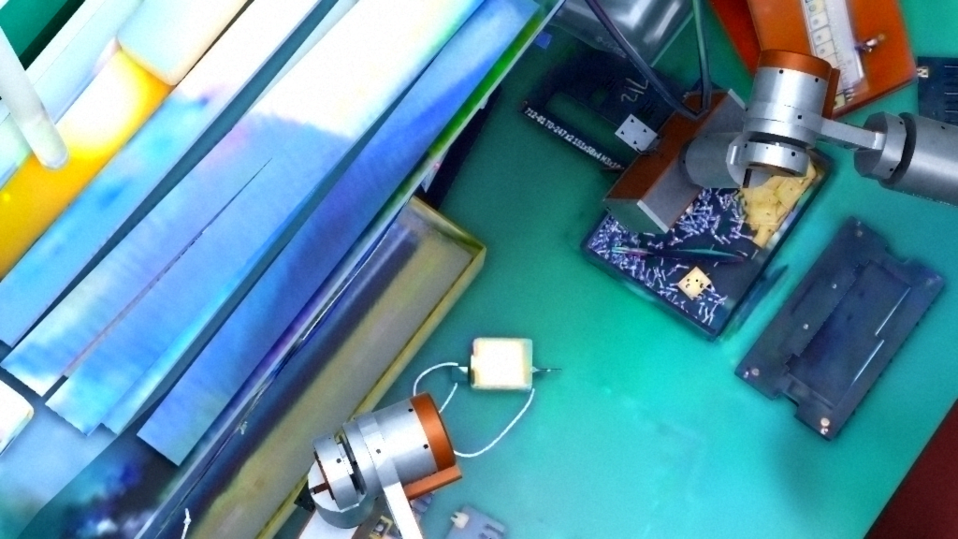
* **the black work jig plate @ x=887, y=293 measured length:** 0.19 meters
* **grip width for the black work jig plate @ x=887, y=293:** 0.12 meters
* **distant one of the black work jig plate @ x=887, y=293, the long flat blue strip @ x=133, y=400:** The black work jig plate
